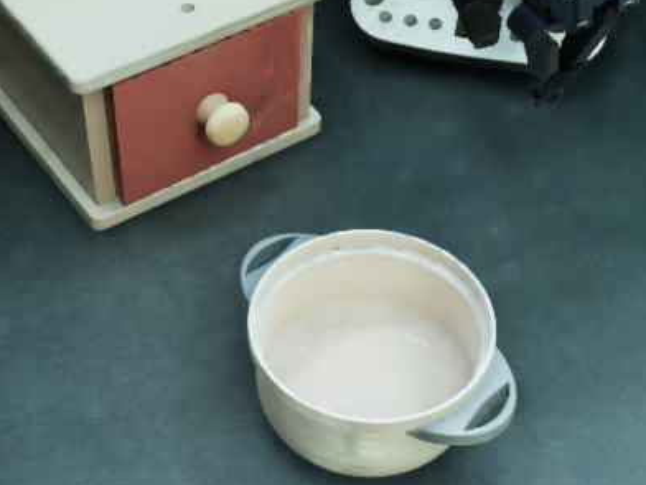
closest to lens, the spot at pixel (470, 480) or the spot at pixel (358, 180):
The spot at pixel (470, 480).
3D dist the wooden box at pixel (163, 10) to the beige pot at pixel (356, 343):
19 cm.
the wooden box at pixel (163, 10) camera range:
69 cm.
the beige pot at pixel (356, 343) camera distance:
68 cm.
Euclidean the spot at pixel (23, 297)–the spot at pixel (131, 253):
6 cm.
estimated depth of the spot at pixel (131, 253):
72 cm.
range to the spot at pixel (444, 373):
67 cm.
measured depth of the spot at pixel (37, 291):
70 cm.
